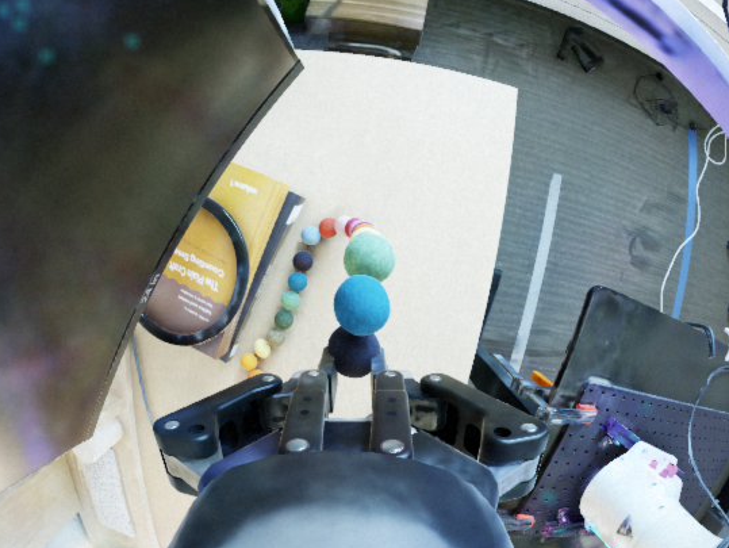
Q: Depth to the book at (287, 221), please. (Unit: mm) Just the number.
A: 443
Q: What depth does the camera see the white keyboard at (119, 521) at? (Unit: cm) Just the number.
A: 52
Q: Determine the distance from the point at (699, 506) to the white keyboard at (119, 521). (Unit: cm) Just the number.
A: 140
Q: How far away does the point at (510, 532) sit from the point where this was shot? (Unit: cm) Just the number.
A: 45
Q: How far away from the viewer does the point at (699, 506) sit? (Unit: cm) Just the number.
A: 44
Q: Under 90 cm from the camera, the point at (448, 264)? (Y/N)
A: Y
